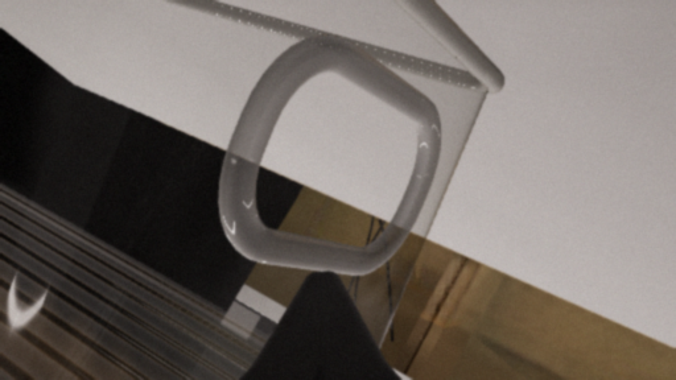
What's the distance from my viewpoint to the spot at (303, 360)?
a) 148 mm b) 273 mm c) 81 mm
c) 81 mm
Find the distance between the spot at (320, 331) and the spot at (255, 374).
13 mm
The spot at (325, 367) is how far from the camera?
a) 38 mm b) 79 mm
b) 79 mm
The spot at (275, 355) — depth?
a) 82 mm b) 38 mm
a) 82 mm
